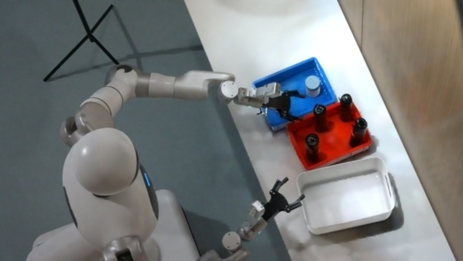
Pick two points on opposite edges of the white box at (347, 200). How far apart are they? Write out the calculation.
Actual size ≈ 21.1 cm
Edge pixels: (339, 164), (353, 226)
Size in pixels = sqrt((353 - 339)^2 + (226 - 164)^2) = 64 px
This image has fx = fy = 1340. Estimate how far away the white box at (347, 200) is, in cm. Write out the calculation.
Distance = focal length * actual size / size in pixels = 1340 * 21.1 / 64 = 441.8 cm
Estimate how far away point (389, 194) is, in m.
4.42
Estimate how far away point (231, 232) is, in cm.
419.5
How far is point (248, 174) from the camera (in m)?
5.23
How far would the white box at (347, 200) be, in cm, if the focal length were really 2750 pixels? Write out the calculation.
Distance = focal length * actual size / size in pixels = 2750 * 21.1 / 64 = 906.6 cm
